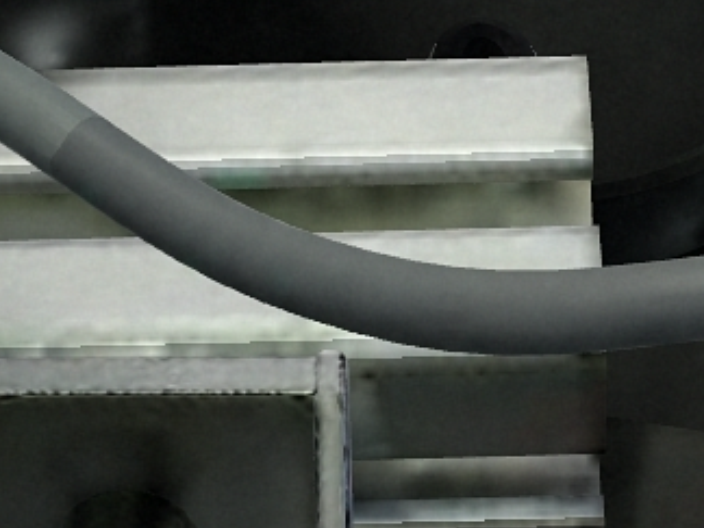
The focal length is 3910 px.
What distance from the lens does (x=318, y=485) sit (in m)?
0.339

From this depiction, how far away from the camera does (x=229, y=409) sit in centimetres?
34.0

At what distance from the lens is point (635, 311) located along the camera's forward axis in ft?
0.908

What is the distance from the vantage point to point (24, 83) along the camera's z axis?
30.6 cm

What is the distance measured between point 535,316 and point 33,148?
0.047m

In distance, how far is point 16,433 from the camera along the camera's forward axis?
0.343 metres

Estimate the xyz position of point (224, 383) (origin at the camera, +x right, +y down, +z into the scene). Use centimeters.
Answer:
(-1.1, 1.0, 34.0)

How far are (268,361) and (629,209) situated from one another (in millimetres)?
80

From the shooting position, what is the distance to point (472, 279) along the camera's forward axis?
0.927 feet

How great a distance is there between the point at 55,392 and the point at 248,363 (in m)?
0.017

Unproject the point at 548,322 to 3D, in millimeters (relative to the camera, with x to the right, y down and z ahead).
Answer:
(14, 4, 279)

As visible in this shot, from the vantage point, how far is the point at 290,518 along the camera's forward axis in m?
0.350

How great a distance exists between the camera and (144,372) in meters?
0.341

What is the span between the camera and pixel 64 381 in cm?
34.0

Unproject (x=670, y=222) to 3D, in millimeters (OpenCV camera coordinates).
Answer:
(34, -4, 416)

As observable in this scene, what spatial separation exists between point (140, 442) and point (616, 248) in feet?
0.287

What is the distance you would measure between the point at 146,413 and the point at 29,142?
0.141ft

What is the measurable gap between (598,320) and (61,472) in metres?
0.082
